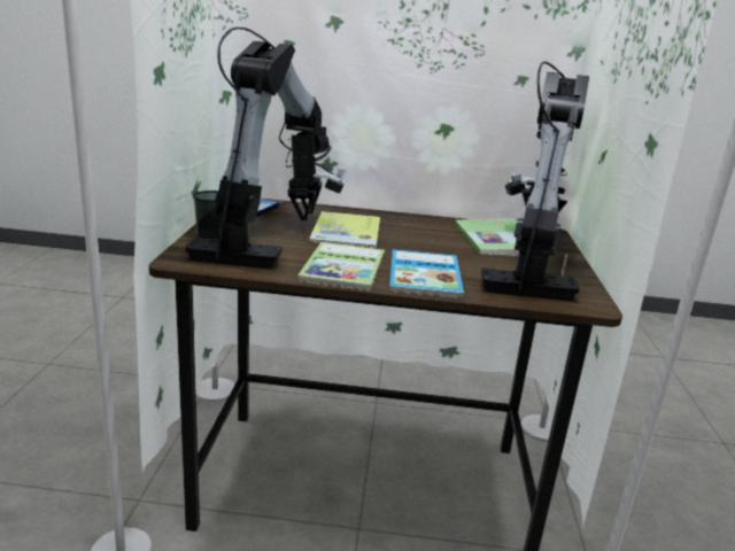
distance from the green cartoon book at (333,257) to the blue book at (403,276) ... 0.6 ft
distance from the point at (412,74) to the point at (734,90) ... 6.2 ft
distance from the point at (262,497) to the point at (234,62) ... 3.8 ft
